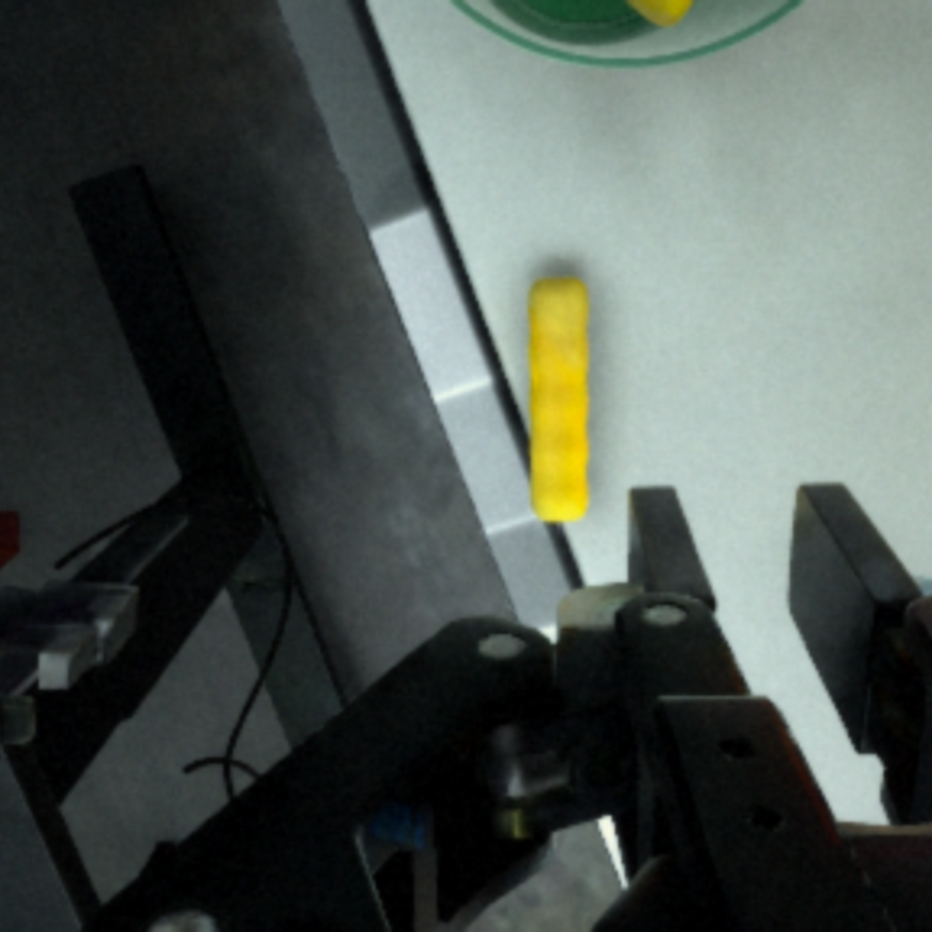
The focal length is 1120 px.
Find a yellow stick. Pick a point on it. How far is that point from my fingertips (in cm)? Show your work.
Where the fingertips would meet: at (730, 547), depth ≈ 16.9 cm
Yellow stick: at (567, 393), depth ≈ 24.6 cm
Forward = object depth - fingertip depth = 24.6 - 16.9 = 7.7 cm
Right of the fingertips ≈ -1.6 cm
Down from the fingertips ≈ -2.8 cm
Total distance = √(forward² + right² + down²) = √(7.7² + (-1.6)² + (-2.8)²) = 8.3 cm
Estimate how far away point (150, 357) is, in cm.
105.5
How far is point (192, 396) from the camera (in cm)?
106.2
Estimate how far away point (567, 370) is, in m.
0.24
